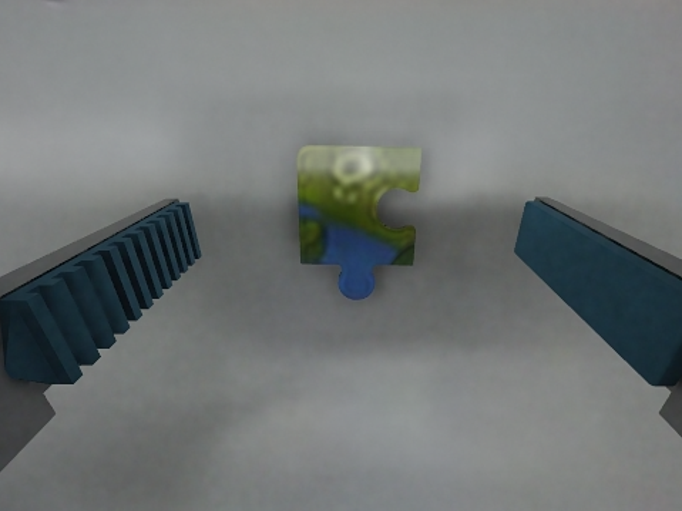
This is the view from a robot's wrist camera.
Operator: Tell me the horizontal and vertical moves to align the end effector with pixel (665, 483). Give it in centimeters. Answer in a sentence.
Robot: It needs 15.1 centimeters to the right and 13.5 centimeters down.
Operator: How much reach is still needed along the approach axis to get level with pixel (665, 483)? Give it in centimeters. Tell me briefly.
Robot: 0.6 centimeters along the approach axis.
Operator: to point at pixel (447, 449) how must the gripper move in left right and up down
Give it in centimeters. Answer in a sentence.
Robot: The move is 4.3 centimeters to the right and 11.3 centimeters down.
Operator: right shift needed to reach pixel (557, 443)? (yes/no)
Robot: yes
Operator: How far must the jaws travel forward to reach the level of pixel (447, 449)? Give it in centimeters. Tell me briefly.
Robot: Still 0.9 centimeters.
Operator: Up or down relative to the camera picture to get the arm pointing at pixel (557, 443)? Answer in a sentence.
Robot: Nudge it down.
Operator: What is the remaining forward travel for the fingers to reach pixel (557, 443)? Give it in centimeters. Tell me briefly.
Robot: Close to 0.9 centimeters.
